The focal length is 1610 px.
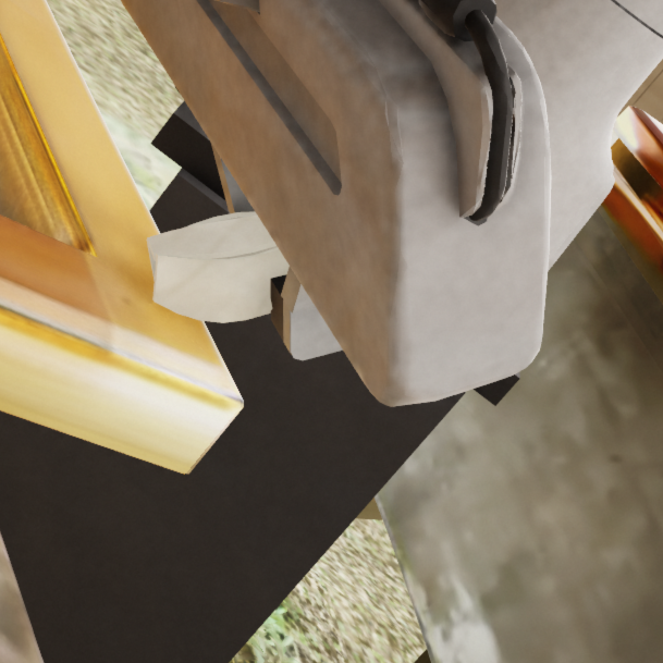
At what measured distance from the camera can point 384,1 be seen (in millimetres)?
312

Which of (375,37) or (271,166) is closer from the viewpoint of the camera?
(375,37)

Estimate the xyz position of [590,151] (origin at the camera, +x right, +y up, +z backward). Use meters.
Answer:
(0.103, 0.071, -0.635)

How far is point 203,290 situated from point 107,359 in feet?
0.128

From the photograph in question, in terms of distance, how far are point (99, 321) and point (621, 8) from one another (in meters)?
0.292

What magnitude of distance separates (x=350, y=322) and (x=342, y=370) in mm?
297

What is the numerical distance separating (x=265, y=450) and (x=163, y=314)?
241mm

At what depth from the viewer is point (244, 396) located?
2.089 feet

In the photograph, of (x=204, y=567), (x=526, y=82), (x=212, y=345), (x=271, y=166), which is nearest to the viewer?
(x=526, y=82)

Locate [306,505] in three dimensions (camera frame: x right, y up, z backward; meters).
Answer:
(-0.010, -0.070, -0.650)

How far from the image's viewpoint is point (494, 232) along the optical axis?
30.8 centimetres

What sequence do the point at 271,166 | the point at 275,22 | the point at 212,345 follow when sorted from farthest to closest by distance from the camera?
the point at 212,345 → the point at 271,166 → the point at 275,22

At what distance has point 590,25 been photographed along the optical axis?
0.594 meters

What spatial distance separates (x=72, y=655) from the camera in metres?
0.683

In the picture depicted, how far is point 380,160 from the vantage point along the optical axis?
297mm

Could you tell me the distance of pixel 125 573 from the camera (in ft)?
2.191

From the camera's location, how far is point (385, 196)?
0.299 metres

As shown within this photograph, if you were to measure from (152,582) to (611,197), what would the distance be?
0.871 m

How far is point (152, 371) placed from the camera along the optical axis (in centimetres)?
38.9

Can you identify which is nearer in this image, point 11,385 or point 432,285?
point 432,285

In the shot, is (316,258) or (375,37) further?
(316,258)

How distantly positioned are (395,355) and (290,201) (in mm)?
54

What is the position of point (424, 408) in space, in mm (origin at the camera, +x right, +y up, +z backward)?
(36, -30, -632)
